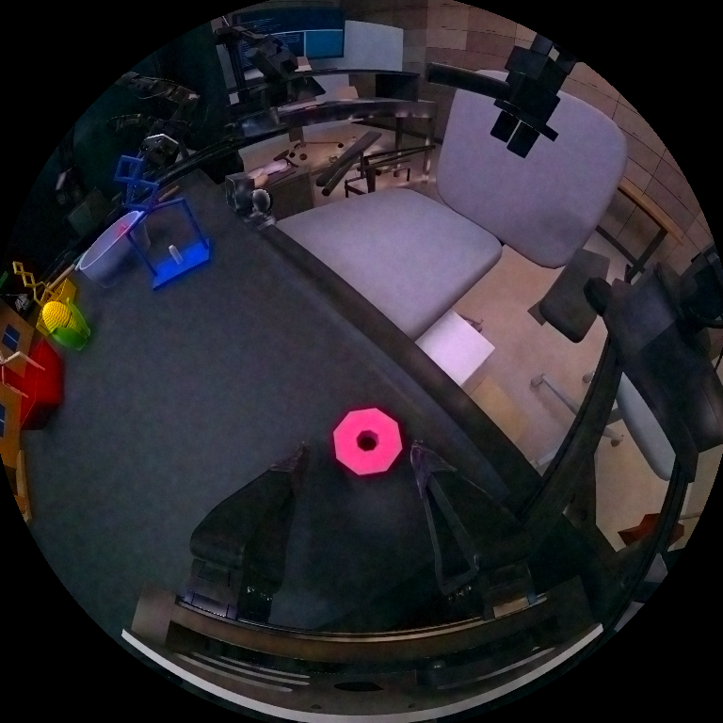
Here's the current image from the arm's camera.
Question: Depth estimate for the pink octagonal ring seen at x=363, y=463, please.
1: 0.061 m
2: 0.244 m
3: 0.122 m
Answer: 3

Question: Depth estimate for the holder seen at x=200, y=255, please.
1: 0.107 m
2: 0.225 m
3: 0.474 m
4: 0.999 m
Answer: 2

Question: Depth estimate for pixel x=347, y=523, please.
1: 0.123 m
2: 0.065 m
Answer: 1

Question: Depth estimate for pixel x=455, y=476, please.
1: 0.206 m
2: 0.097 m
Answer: 2

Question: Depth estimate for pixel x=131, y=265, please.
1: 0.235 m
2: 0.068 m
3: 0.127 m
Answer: 1

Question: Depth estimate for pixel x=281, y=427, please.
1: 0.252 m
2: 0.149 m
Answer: 2

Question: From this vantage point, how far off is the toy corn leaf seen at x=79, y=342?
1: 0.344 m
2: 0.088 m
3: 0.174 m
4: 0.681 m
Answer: 3

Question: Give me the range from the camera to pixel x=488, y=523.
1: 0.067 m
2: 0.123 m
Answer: 1

